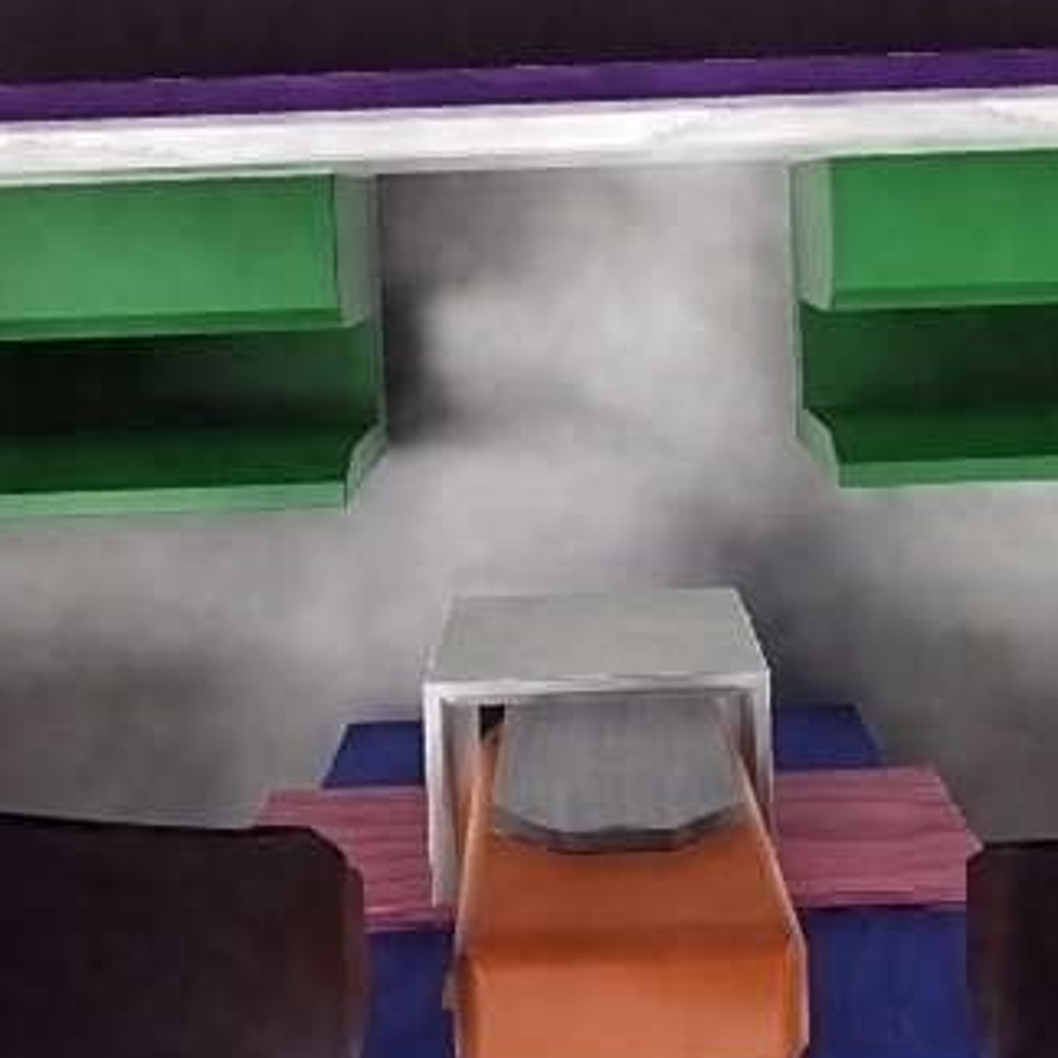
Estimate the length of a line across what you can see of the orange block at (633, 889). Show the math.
Physical size ≈ 2.1 cm
Edge pixels: (462, 896), (782, 883)
Size in pixels = √((782 − 462)² + (896 − 883)²) = 320 px
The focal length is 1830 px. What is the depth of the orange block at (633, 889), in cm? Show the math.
Distance = focal length × physical size / size in pixels = 1830 × 2.1 / 320 = 12.0 cm
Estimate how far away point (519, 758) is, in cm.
14.0
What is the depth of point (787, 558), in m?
0.215
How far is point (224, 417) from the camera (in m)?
0.206
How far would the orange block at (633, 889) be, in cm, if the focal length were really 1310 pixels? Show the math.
Distance = focal length × physical size / size in pixels = 1310 × 2.1 / 320 = 8.6 cm
